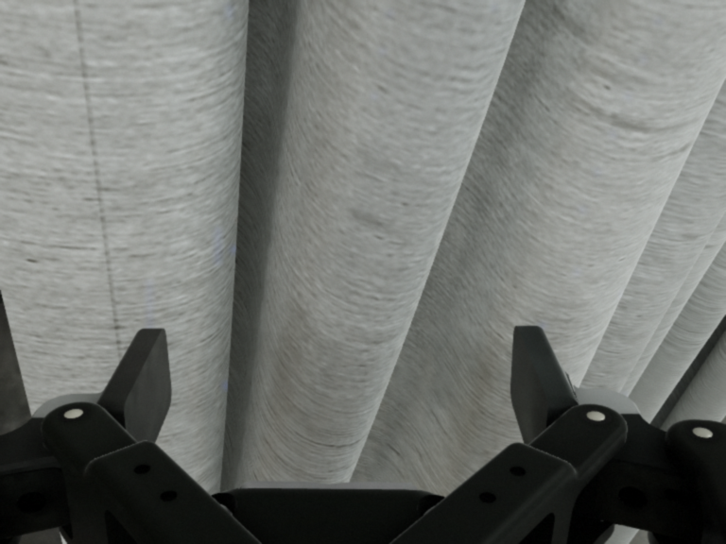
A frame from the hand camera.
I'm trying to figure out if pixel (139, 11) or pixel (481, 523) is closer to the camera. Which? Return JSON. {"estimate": "pixel (481, 523)"}
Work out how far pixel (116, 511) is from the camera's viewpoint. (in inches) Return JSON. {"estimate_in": 4.9}
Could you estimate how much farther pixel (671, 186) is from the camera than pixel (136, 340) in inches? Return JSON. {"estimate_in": 3.9}
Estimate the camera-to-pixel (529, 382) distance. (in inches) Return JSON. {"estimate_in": 7.0}
